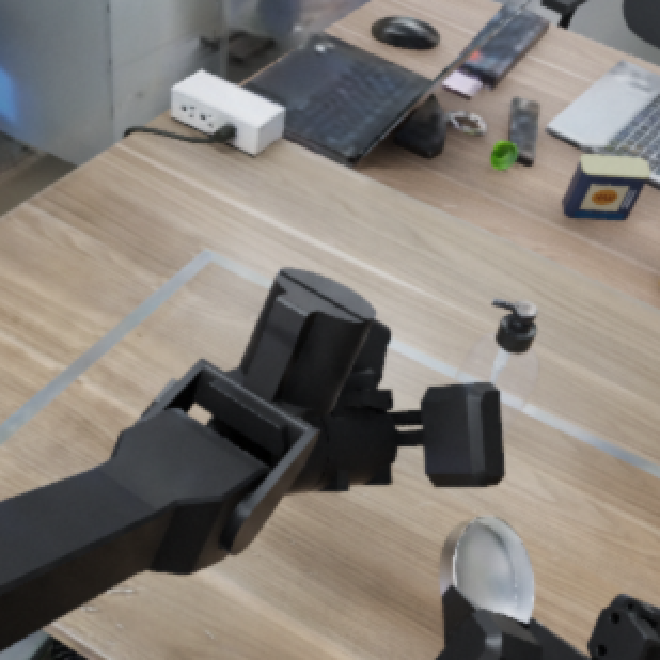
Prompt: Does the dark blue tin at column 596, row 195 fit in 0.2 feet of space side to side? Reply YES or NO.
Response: NO

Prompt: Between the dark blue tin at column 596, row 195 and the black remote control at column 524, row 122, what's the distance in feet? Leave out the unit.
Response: 0.7

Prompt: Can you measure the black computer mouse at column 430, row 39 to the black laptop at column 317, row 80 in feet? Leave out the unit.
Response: 0.9

